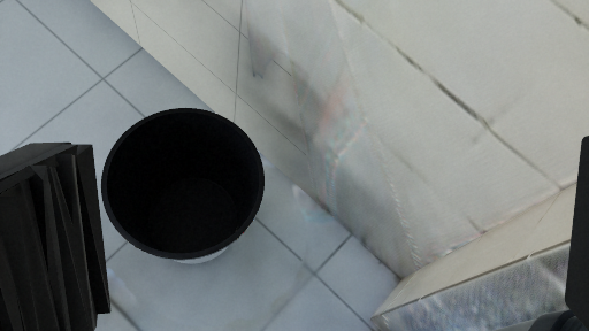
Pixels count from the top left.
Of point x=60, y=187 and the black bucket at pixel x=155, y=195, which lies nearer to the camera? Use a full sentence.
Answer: Of the black bucket at pixel x=155, y=195 and point x=60, y=187, the one nearer the lens is point x=60, y=187.
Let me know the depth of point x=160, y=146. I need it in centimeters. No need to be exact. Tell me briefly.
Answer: The camera is separated from point x=160, y=146 by 118 cm.
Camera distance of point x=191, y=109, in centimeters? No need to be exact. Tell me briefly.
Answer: The range from the camera to point x=191, y=109 is 110 cm.
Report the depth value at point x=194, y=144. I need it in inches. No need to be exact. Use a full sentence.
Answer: Relative to the camera, point x=194, y=144 sits at a depth of 48 in.
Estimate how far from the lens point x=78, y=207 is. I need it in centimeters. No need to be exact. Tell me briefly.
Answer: The camera sees point x=78, y=207 at a depth of 8 cm.
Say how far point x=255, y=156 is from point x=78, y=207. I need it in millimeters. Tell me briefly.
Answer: Going straight from point x=255, y=156 to point x=78, y=207 covers 1006 mm.
